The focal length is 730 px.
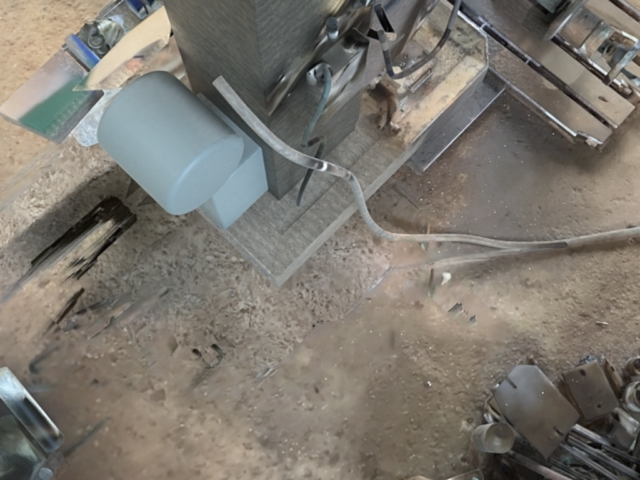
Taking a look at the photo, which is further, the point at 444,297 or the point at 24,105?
the point at 444,297

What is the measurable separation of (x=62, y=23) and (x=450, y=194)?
1729 millimetres

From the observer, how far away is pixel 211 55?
1.936 metres

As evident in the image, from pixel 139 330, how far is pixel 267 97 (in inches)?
46.36

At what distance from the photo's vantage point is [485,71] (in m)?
2.754

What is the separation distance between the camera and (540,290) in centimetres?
271.7

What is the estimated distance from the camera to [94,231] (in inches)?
108.67

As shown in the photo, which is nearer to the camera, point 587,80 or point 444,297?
point 444,297

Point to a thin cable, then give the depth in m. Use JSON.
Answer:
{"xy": [323, 99], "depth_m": 1.898}

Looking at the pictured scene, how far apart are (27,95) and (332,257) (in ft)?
3.946

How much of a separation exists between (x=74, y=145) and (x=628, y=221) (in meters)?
2.163

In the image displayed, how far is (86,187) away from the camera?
280.5cm

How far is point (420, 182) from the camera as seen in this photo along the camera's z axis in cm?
282.5

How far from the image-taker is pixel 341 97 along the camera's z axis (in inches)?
82.94

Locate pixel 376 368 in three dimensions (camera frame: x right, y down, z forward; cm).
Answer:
(20.4, 46.4, 263.2)

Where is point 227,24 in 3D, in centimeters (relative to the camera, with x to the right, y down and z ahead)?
(-21.1, -49.3, 166.8)

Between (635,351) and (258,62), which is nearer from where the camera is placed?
(258,62)

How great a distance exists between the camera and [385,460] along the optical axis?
2550 millimetres
